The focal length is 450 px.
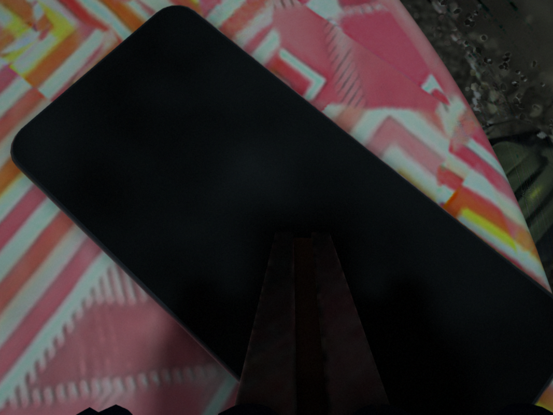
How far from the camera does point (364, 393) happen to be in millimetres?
66

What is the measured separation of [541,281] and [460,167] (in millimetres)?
41

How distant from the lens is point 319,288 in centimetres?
9.0

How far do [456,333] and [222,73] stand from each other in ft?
0.34

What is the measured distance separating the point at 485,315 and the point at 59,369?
118 millimetres

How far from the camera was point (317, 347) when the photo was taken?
0.08m

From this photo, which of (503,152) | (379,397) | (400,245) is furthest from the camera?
(503,152)

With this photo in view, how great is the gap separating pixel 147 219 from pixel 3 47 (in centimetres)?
8.7

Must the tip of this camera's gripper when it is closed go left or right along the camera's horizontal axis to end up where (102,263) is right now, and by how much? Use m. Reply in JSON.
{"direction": "left", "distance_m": 0.058}

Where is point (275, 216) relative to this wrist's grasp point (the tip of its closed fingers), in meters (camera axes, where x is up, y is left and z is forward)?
(0.014, 0.007, 0.015)

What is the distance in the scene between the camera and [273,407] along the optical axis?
64 mm

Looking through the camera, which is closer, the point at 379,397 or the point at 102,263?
the point at 379,397

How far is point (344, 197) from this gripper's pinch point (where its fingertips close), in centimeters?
2.9

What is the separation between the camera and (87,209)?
13.1 centimetres

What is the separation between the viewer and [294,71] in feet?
0.50

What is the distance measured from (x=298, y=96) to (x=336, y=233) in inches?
1.76

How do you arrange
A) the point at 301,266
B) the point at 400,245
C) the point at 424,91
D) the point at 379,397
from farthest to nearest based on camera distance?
the point at 424,91, the point at 400,245, the point at 301,266, the point at 379,397

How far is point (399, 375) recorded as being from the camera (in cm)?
11.6

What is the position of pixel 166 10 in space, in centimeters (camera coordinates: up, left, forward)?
(6.5, 3.6, 15.0)

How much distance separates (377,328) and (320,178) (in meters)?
0.04

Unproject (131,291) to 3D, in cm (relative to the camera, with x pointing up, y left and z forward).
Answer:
(-2.5, 4.2, 13.4)

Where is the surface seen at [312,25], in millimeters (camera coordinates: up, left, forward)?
(64, -13, 158)

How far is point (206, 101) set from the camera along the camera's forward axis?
14.0 cm

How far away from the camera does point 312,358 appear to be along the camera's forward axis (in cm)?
7.4

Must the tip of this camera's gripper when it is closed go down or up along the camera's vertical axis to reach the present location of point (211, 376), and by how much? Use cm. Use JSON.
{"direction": "down", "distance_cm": 3.0}

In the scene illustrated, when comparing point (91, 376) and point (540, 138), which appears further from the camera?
point (540, 138)

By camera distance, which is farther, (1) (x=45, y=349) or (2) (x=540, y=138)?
(2) (x=540, y=138)
